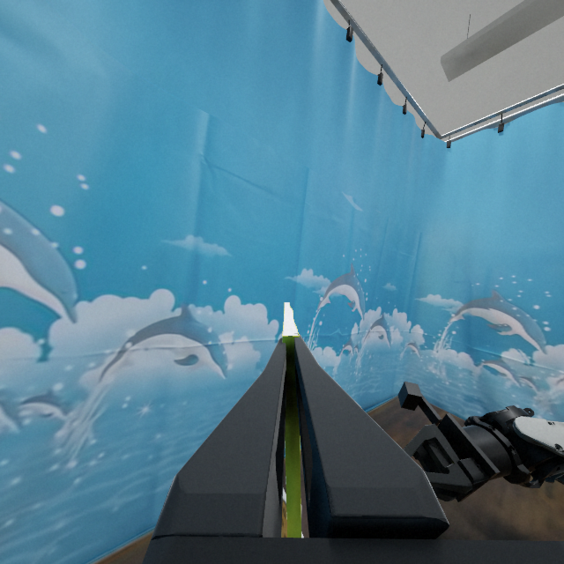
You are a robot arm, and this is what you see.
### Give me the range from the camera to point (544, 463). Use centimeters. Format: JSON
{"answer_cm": 26.8}

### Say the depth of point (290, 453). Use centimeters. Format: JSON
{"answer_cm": 10.2}

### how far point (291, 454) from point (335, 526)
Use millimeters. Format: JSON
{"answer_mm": 83}

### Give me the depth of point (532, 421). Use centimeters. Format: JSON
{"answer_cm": 28.0}

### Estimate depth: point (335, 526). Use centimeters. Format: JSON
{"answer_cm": 3.4}

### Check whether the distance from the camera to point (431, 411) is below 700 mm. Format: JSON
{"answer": true}

